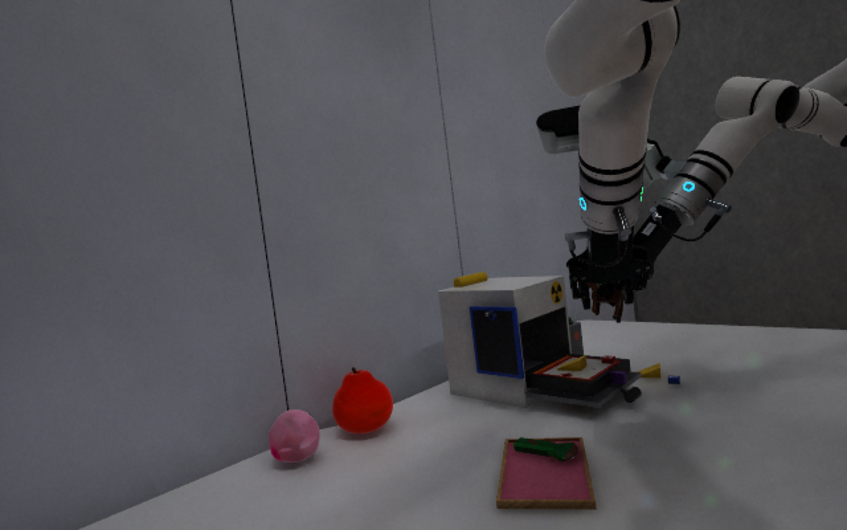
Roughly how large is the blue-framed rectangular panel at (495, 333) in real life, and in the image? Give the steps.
True size ≈ 10.1 cm
Opposite edges: (492, 306), (500, 376)
Size in the image = √((500 − 492)² + (376 − 306)²) = 70 px
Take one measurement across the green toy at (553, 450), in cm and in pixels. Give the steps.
True size ≈ 7.1 cm
Opposite edges: (513, 446), (576, 453)
Size in the image = √((576 − 513)² + (453 − 446)²) = 63 px
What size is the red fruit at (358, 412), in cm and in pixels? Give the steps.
True size ≈ 8.0 cm
Opposite edges: (348, 431), (377, 379)
Size in the image = √((377 − 348)² + (431 − 379)²) = 60 px
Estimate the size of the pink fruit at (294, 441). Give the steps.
True size ≈ 6.2 cm
Opposite edges: (294, 409), (294, 462)
Size in the image = 462 − 409 = 53 px
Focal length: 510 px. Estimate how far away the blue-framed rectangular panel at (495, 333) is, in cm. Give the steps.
Distance = focal length × true size ÷ size in the image = 510 × 10.1 ÷ 70 = 73.6 cm
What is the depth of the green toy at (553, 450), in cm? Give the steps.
Distance = focal length × true size ÷ size in the image = 510 × 7.1 ÷ 63 = 57.5 cm
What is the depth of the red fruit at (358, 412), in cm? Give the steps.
Distance = focal length × true size ÷ size in the image = 510 × 8.0 ÷ 60 = 68.0 cm
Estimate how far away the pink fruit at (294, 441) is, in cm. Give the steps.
Distance = focal length × true size ÷ size in the image = 510 × 6.2 ÷ 53 = 59.7 cm
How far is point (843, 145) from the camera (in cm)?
76.7
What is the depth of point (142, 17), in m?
0.612
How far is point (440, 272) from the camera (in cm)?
95.2
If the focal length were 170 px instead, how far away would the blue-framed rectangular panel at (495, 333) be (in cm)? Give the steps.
Distance = focal length × true size ÷ size in the image = 170 × 10.1 ÷ 70 = 24.5 cm
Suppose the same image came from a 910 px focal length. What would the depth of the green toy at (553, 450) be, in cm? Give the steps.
Distance = focal length × true size ÷ size in the image = 910 × 7.1 ÷ 63 = 102.6 cm
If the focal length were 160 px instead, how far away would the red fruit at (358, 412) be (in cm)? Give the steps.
Distance = focal length × true size ÷ size in the image = 160 × 8.0 ÷ 60 = 21.3 cm
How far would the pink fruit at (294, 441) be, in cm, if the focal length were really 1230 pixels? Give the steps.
Distance = focal length × true size ÷ size in the image = 1230 × 6.2 ÷ 53 = 143.9 cm
